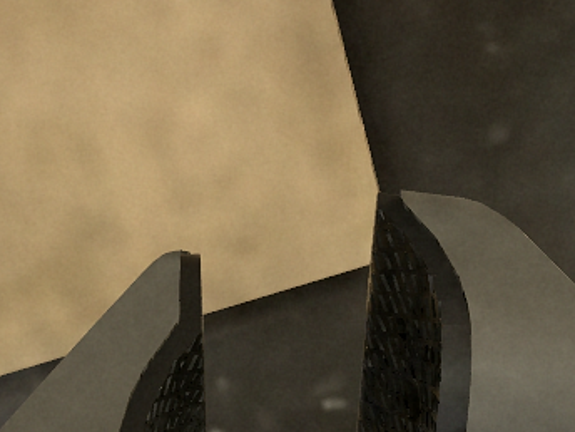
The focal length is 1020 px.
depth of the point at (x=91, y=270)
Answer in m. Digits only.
0.223
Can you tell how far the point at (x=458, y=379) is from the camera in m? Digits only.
0.088
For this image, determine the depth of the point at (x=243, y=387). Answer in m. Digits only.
0.254
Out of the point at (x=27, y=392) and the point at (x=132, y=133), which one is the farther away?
point at (x=27, y=392)
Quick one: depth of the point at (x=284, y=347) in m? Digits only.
0.252
